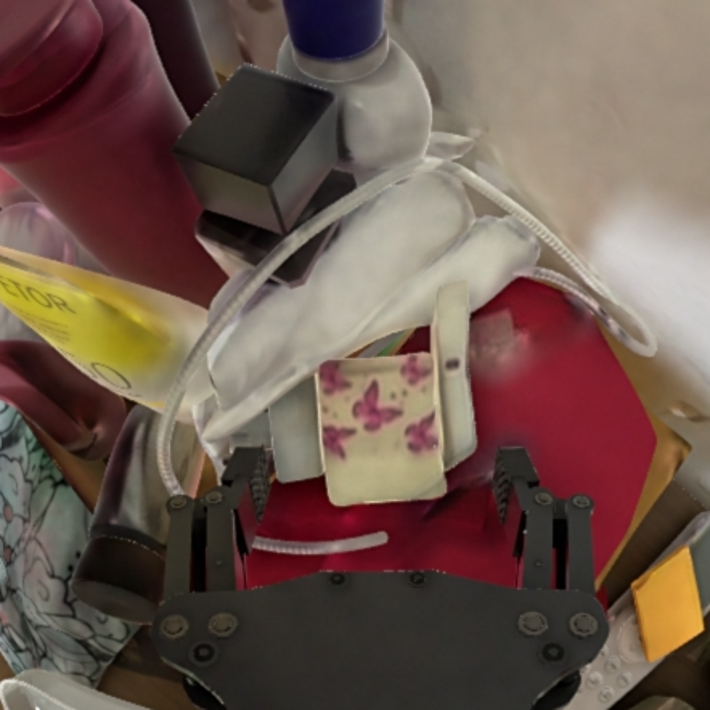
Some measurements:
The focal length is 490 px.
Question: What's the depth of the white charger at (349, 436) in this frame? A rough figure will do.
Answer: roughly 15 cm

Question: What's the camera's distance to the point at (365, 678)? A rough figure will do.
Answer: roughly 7 cm

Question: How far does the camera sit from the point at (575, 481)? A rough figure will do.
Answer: roughly 16 cm

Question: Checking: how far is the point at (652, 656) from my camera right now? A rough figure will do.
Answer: roughly 18 cm

